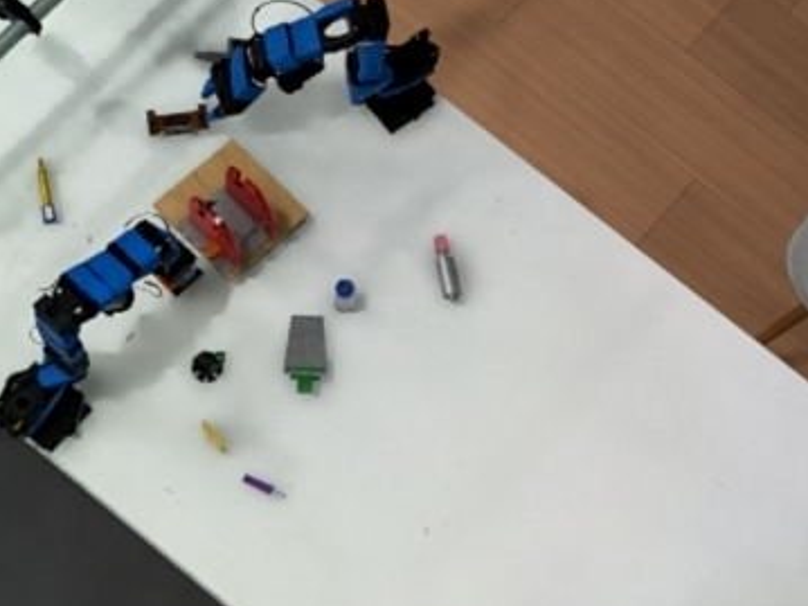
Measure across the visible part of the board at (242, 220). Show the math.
Real size ≈ 15.3 cm
Opposite edges: (193, 171), (272, 249)
Size in the image = sqrt((272 - 193)^2 + (249 - 171)^2) = 111 px
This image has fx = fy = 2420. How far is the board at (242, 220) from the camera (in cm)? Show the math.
Distance = focal length * real size / size in the image = 2420 * 15.3 / 111 = 333.6 cm
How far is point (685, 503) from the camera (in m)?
3.17
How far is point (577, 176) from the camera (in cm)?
415.6
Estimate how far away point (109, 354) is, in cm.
315.2
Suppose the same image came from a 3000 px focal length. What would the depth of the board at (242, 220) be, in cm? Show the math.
Distance = focal length * real size / size in the image = 3000 * 15.3 / 111 = 413.5 cm
